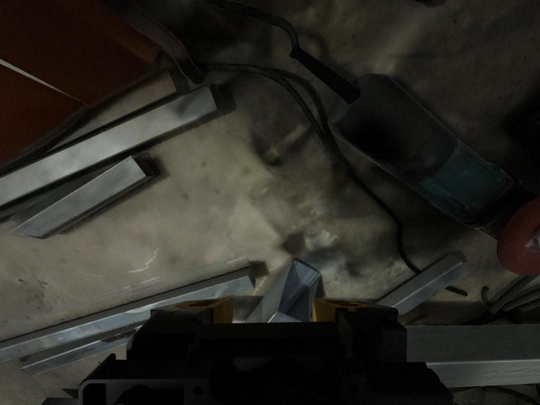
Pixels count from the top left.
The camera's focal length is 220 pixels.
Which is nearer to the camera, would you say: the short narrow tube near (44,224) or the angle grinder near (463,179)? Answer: angle grinder
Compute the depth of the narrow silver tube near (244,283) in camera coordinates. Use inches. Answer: 11.5
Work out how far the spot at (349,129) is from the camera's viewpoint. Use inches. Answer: 7.8
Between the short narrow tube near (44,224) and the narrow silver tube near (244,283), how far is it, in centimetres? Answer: 25.3
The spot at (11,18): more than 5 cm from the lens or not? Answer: Yes.
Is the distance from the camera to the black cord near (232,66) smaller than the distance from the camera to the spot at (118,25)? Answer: No.
